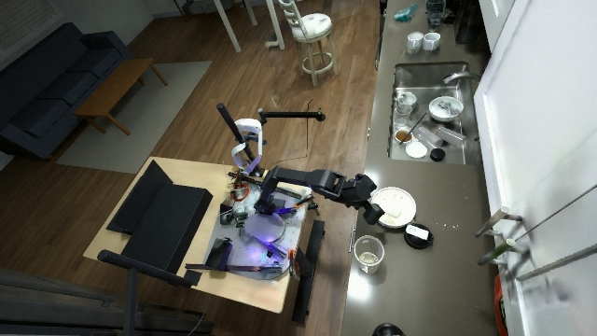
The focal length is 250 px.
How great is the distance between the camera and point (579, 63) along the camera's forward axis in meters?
0.334

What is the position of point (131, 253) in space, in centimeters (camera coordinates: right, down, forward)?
(-82.8, 42.2, 124.7)

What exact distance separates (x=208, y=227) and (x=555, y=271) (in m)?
1.309

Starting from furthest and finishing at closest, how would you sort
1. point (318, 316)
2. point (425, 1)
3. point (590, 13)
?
point (425, 1), point (318, 316), point (590, 13)

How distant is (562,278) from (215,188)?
4.668 ft

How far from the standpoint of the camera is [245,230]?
4.091 feet

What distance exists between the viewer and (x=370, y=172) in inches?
45.82

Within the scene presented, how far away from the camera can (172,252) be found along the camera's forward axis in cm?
120.3

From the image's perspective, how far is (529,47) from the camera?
46.3cm

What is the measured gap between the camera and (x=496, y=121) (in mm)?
571

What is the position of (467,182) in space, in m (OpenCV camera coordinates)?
(0.697, 0.060, 1.038)

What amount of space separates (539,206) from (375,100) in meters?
1.124

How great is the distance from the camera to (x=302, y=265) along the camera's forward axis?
147.5 centimetres

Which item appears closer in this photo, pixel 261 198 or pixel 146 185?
pixel 261 198

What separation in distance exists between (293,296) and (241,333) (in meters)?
0.430

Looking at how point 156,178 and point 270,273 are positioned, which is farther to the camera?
point 156,178

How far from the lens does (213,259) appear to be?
3.525 feet

